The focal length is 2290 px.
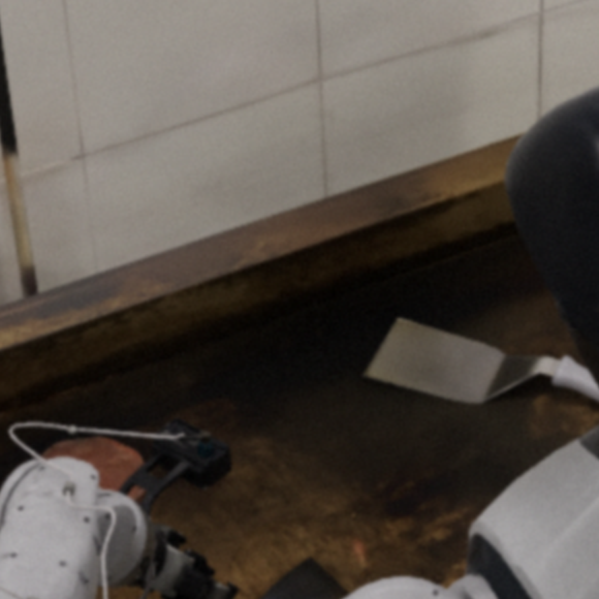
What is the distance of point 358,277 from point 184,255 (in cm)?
21.8

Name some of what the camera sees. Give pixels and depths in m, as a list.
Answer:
- white handled metal spatula (451,366): 2.510 m

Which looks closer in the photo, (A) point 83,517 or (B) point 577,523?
(B) point 577,523

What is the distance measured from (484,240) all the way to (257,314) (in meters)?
0.29

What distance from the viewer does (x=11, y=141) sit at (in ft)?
8.41

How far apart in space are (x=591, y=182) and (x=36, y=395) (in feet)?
3.47

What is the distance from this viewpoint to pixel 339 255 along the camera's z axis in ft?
8.47

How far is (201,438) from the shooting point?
201.5 centimetres

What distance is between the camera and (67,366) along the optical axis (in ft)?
8.18

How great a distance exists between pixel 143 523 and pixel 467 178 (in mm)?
814

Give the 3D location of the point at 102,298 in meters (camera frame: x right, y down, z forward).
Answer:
(-0.213, -0.001, 2.479)

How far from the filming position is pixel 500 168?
263.5cm

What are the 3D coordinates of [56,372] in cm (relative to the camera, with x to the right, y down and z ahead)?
(-26.3, 7.9, 249.0)

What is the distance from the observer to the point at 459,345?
253.5 centimetres

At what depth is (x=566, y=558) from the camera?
1.64m

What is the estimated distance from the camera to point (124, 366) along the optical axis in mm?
2530
